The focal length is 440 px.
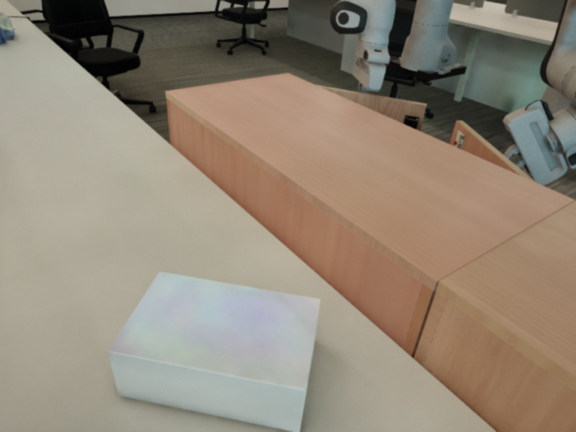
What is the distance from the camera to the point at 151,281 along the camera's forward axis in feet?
2.559

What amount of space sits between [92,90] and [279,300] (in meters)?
1.308

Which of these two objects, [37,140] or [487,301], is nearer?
[487,301]

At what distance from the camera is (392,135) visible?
1020 mm

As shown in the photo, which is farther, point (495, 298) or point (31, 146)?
point (31, 146)

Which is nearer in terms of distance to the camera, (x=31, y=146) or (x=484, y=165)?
(x=484, y=165)

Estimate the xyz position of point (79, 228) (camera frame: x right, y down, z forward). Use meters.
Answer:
(-0.426, 0.025, 0.897)

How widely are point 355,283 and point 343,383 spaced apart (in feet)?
0.580

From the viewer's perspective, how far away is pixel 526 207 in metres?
0.782

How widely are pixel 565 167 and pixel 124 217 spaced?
0.998 meters

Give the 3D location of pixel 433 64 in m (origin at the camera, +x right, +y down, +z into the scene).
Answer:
(0.472, -0.491, 1.423)

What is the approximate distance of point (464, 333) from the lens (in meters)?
0.591

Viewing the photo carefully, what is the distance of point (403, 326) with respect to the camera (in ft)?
2.241

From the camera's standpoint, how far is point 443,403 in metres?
0.613

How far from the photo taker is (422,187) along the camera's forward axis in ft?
2.693

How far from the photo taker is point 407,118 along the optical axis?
131.3cm

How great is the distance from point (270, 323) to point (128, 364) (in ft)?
0.609
